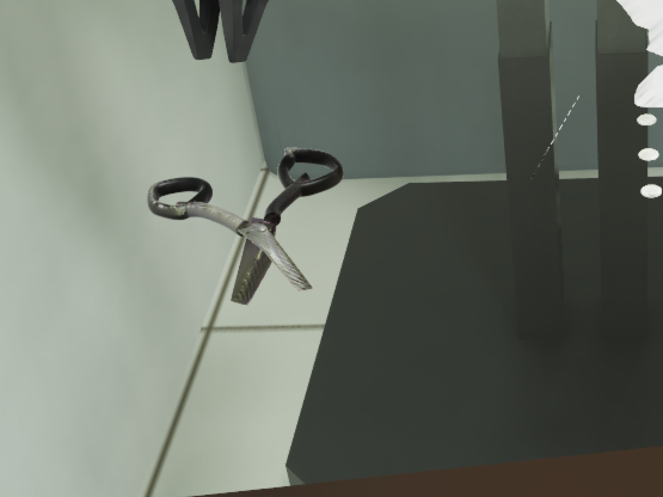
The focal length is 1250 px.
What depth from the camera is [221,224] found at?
70.8 centimetres

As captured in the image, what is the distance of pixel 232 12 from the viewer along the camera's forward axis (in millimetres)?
676

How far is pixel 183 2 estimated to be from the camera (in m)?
0.686

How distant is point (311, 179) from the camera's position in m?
0.724

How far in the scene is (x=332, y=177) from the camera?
0.726 metres

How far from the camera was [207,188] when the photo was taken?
733 millimetres

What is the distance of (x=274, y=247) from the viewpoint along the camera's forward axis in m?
0.680

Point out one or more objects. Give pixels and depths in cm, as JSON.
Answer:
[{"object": "black handled scissors", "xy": [259, 235], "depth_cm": 69.0}]

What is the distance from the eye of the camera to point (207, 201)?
0.731 meters
